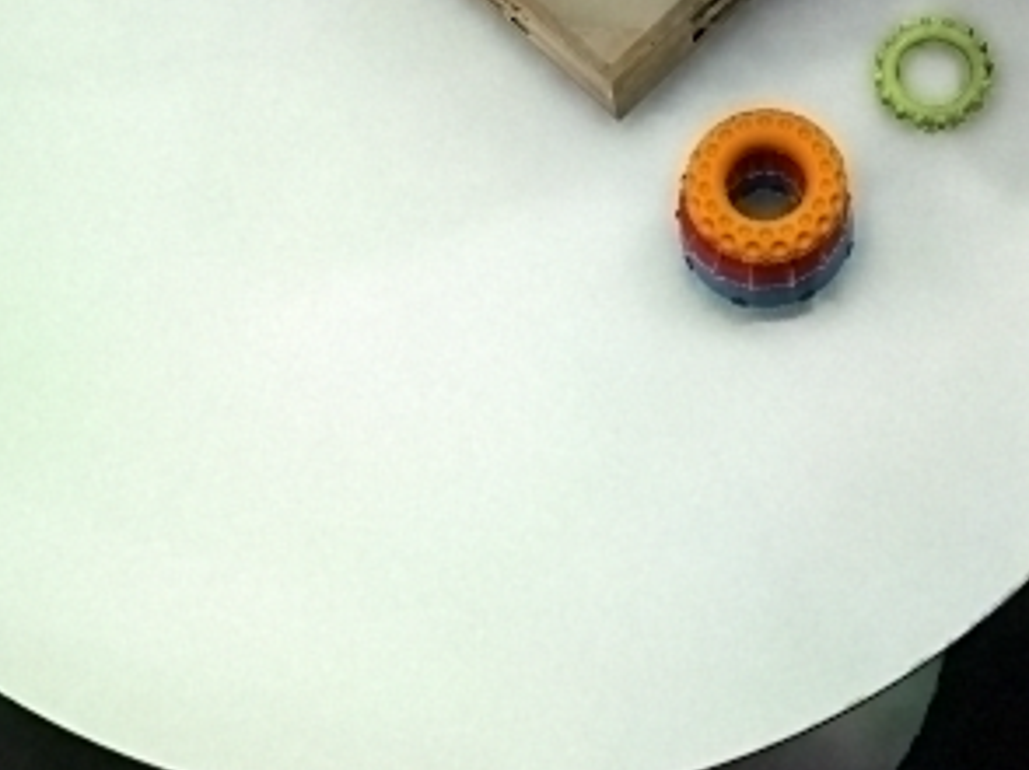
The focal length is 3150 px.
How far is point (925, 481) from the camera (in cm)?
172.9
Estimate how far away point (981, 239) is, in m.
1.769
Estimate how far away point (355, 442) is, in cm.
174.1
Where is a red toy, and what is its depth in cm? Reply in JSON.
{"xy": [715, 264], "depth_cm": 171.3}
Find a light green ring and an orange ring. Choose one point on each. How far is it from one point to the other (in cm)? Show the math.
Light green ring: at (915, 113), depth ≈ 178.1 cm
Orange ring: at (705, 197), depth ≈ 169.4 cm
Difference in the image plane ≈ 12.9 cm
Depth difference = 178.1 − 169.4 = 8.7 cm
Straight-line distance = √(difference in the image plane² + depth difference²) = √(12.9² + 8.7²) = 15.6 cm
